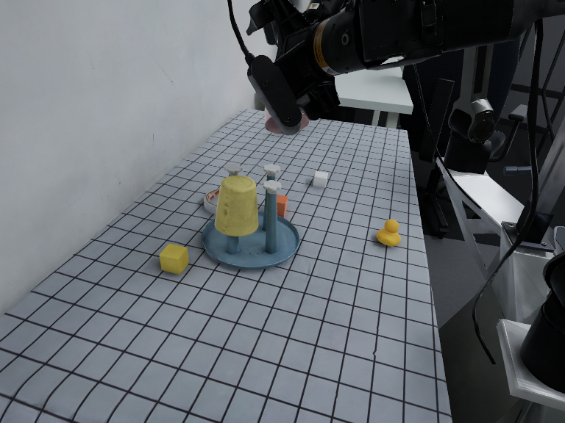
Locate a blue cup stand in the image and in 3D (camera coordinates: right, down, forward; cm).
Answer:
(265, 244), at (-3.0, 6.0, 69.4)

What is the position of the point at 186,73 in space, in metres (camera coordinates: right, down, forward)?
(-0.238, -0.344, 0.963)

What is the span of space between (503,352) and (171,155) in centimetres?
79.2

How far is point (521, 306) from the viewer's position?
713 mm

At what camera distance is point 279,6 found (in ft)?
1.416

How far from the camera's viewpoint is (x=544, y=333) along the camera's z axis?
1.412 ft

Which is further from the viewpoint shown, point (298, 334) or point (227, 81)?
point (227, 81)

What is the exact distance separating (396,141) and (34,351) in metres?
1.102

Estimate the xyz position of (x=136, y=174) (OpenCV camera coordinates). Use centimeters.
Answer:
(-30.8, -7.8, 81.9)

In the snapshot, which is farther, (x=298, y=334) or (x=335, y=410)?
(x=298, y=334)

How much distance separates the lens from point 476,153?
0.912m

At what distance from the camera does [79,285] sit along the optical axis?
60.1 cm

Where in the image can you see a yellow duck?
(390, 233)

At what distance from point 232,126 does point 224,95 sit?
0.329 ft

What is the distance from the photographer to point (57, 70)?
0.565 meters

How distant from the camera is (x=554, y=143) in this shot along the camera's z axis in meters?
0.640

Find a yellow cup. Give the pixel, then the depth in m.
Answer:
(243, 211), 0.626 m

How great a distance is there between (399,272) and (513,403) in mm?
335

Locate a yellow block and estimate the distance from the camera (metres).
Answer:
(170, 255), 0.625 metres

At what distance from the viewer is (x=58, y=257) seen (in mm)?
632

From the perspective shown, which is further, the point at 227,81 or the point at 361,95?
the point at 361,95
